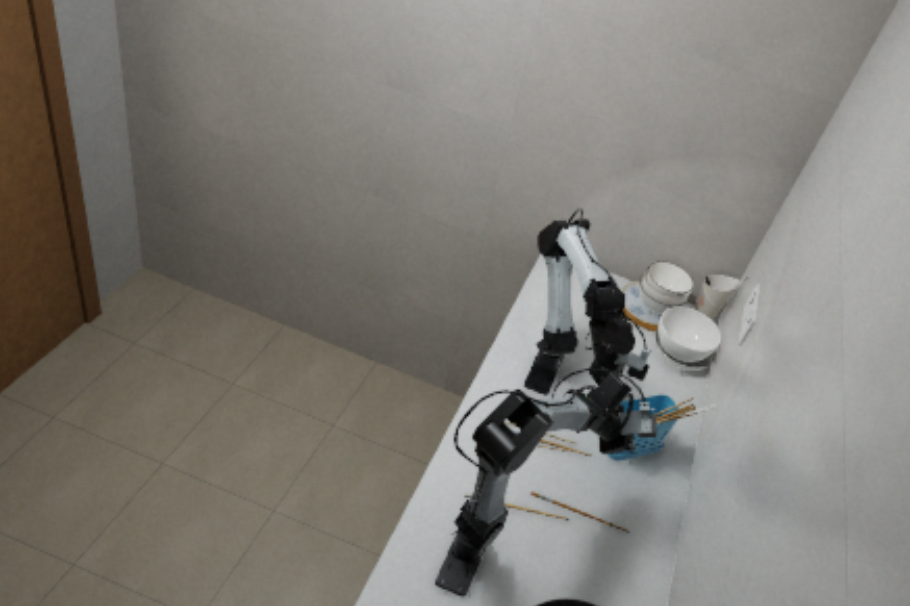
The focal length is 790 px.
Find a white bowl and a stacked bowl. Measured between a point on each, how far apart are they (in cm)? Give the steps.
White bowl: at (688, 338), depth ≈ 236.5 cm
Stacked bowl: at (677, 280), depth ≈ 243.0 cm
Gap across the image ≈ 17.8 cm
Depth gap = 243.0 - 236.5 = 6.5 cm
Distance = √(gap across the image² + depth gap²) = √(17.8² + 6.5²) = 18.9 cm
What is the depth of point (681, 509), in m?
1.912
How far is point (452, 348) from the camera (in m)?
2.956
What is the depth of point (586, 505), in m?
1.852
